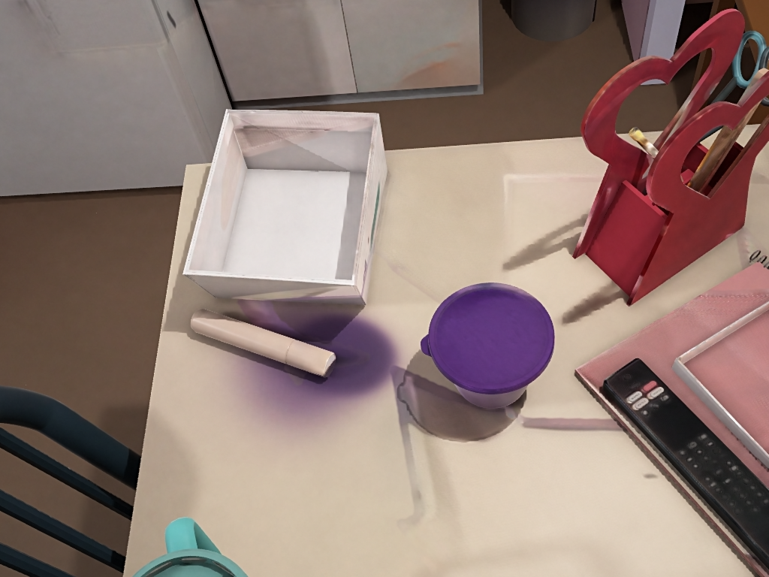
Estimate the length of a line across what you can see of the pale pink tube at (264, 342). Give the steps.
True span ≈ 15.9 cm
Edges: (191, 317), (334, 366)
Span in the image = sqrt((334 - 191)^2 + (366 - 317)^2) = 151 px
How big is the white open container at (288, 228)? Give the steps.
True span ≈ 21.2 cm
Edges: (281, 301), (290, 110)
Span in the image = sqrt((290 - 281)^2 + (301 - 110)^2) = 191 px
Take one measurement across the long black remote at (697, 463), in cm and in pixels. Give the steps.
True span ≈ 4.6 cm
Edges: (683, 476), (722, 441)
Span in the image = sqrt((722 - 683)^2 + (476 - 441)^2) = 52 px
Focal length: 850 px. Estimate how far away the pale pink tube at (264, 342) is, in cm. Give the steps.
Depth = focal length * true span / span in the image = 850 * 15.9 / 151 = 89.5 cm
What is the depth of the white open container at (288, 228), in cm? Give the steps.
Depth = focal length * true span / span in the image = 850 * 21.2 / 191 = 94.3 cm
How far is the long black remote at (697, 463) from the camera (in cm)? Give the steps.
Depth = focal length * true span / span in the image = 850 * 4.6 / 52 = 75.2 cm
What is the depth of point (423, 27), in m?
1.935
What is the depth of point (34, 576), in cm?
79.7
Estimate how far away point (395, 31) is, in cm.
194.7
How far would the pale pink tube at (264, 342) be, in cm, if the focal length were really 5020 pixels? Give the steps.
Depth = focal length * true span / span in the image = 5020 * 15.9 / 151 = 528.6 cm
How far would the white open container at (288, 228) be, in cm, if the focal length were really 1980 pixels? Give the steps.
Depth = focal length * true span / span in the image = 1980 * 21.2 / 191 = 219.8 cm
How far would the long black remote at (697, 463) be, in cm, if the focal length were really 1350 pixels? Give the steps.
Depth = focal length * true span / span in the image = 1350 * 4.6 / 52 = 119.4 cm
